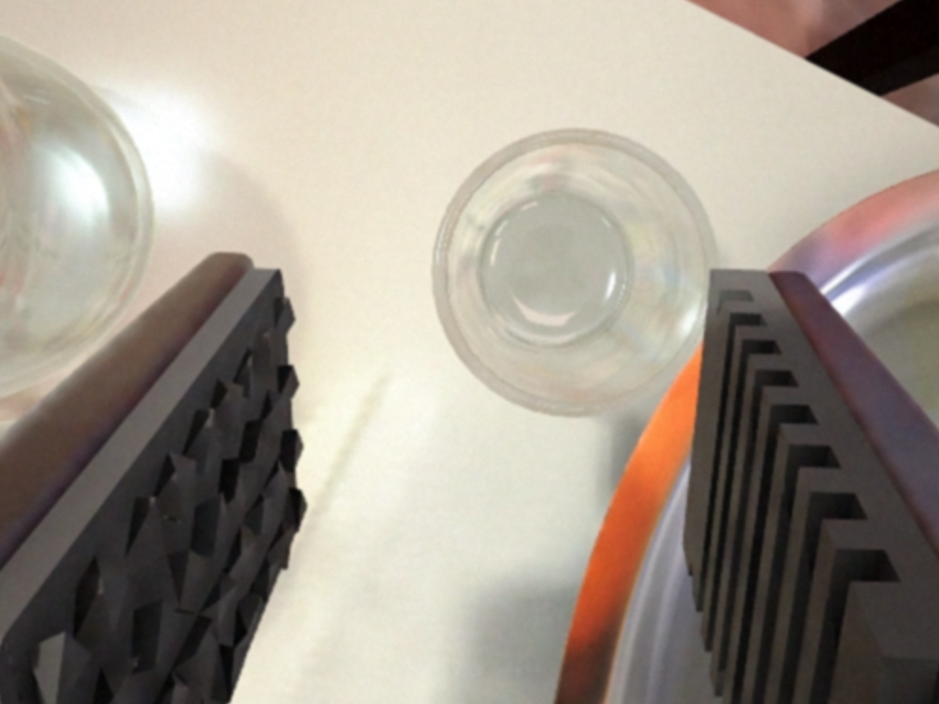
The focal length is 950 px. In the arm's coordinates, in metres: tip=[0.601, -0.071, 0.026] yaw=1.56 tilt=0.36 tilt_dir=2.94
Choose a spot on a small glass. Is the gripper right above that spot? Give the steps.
Small glass: pixel (574, 272)
Spot straight below the gripper: (483, 314)
Gap right in the picture: about 0.020 m
Gap up in the picture: about 0.009 m
Picture right, in the arm's axes = (cos(yaw), sin(yaw)) = (cos(1.56), sin(1.56)) = (0.011, 1.000)
Picture up, in the arm's axes = (-sin(yaw), cos(yaw)) = (-1.000, 0.011)
Move = gap right * picture right + gap up * picture up = 0.020 * (0.011, 1.000) + 0.009 * (-1.000, 0.011) = (-0.009, 0.020) m
Target = tip + move = (0.601, -0.071) + (-0.009, 0.020) = (0.592, -0.051) m
Distance to move = sqrt((-0.009)^2 + 0.020^2) = 0.022 m
Lined up (within 0.02 m)? 0.022 >= 0.02, so no
